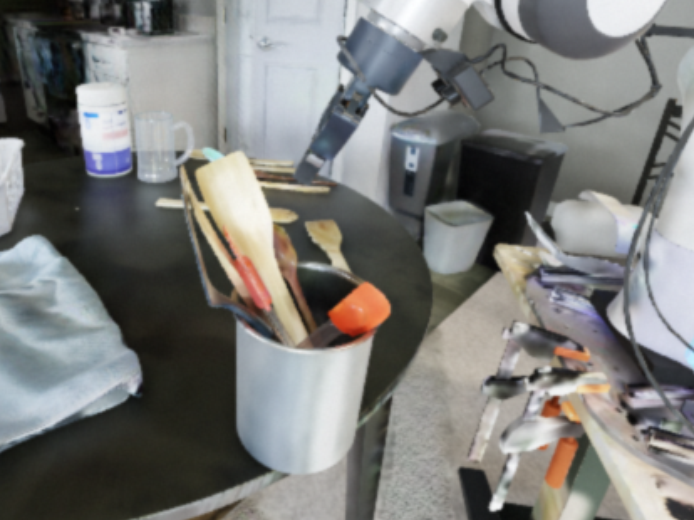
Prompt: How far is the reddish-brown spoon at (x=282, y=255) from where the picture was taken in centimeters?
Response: 51.6 cm from the camera.

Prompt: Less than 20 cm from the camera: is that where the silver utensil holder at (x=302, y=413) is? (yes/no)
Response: No

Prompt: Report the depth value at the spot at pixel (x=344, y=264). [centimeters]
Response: Depth: 83.4 cm.

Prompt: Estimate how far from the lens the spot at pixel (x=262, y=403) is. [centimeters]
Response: About 45.8 cm.

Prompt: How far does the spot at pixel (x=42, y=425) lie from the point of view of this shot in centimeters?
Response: Looks like 46.8 cm.

